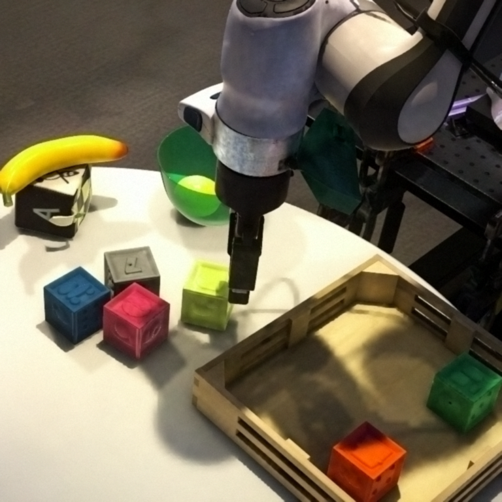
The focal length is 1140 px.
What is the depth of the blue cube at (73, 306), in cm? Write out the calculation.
True span ≈ 7.5 cm
Edges: (55, 328), (97, 279)
Apparent span = √((97 - 55)² + (328 - 279)²) = 65 px
Depth = focal length × true span / apparent span = 1140 × 7.5 / 65 = 131.5 cm
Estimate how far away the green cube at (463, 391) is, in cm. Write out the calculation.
True span ≈ 7.4 cm
Edges: (443, 418), (484, 365)
Apparent span = √((484 - 443)² + (418 - 365)²) = 67 px
Depth = focal length × true span / apparent span = 1140 × 7.4 / 67 = 125.9 cm
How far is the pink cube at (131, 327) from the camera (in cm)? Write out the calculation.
True span ≈ 7.4 cm
Edges: (118, 348), (153, 293)
Apparent span = √((153 - 118)² + (348 - 293)²) = 65 px
Depth = focal length × true span / apparent span = 1140 × 7.4 / 65 = 129.8 cm
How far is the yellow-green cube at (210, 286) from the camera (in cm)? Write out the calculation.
True span ≈ 7.5 cm
Edges: (202, 326), (215, 263)
Apparent span = √((215 - 202)² + (326 - 263)²) = 64 px
Depth = focal length × true span / apparent span = 1140 × 7.5 / 64 = 133.6 cm
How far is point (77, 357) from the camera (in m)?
1.279
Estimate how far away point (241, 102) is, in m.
1.043
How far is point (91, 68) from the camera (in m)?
3.019
